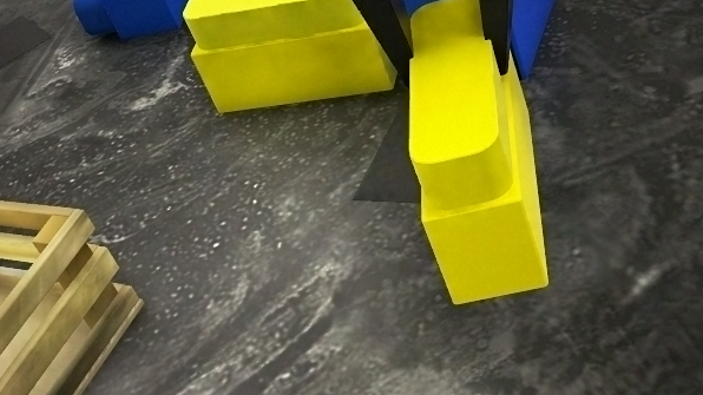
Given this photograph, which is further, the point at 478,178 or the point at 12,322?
the point at 12,322

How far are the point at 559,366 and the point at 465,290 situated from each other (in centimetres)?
7.4

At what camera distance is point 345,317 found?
0.524 m

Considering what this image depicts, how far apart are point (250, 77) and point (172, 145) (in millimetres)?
54

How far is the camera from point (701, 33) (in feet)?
1.918

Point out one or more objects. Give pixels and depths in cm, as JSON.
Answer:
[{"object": "yellow block", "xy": [449, 98], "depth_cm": 40.7}]

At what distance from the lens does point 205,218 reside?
602 mm

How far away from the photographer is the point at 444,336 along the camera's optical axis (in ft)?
1.636

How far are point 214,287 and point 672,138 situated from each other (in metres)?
0.207

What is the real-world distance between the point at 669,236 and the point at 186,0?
36.0 cm

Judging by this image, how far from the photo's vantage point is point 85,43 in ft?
2.504

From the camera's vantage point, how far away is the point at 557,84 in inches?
23.28

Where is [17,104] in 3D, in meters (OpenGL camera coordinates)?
(-0.191, 0.053, -0.736)

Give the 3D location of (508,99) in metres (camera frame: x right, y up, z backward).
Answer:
(0.053, 0.033, -0.430)

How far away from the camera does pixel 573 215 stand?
20.67 inches

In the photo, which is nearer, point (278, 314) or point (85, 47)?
point (278, 314)

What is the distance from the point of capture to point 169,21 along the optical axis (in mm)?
736
